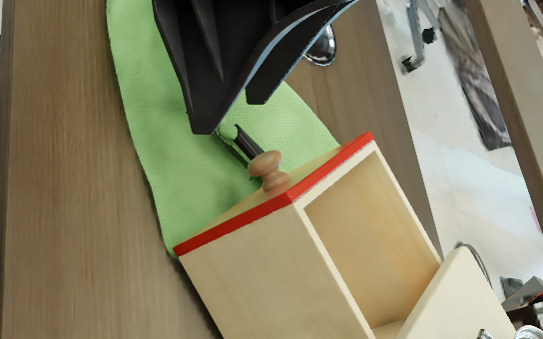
Guess how far point (35, 190) is from the lens. (in meters) Reply in plain English. The depth is 0.345 m.
Could you work out the distance between point (251, 17) and point (272, 265)? (in meters) Reply in plain English. Straight line: 0.128 m.
Of point (460, 289) and point (251, 17), which sits deeper in the scene? Reply in plain English. Point (460, 289) is the more distant one.
Quick one: depth of point (290, 329)? (in meters) Reply in plain English. Depth: 0.364 m.
Please estimate how far point (35, 190) lies from point (85, 247). (in meters) Reply in plain English. Best guess: 0.039 m.
how far away is point (272, 265) from the camera in this shot
(in meters) Reply in plain English. The depth is 0.356 m.
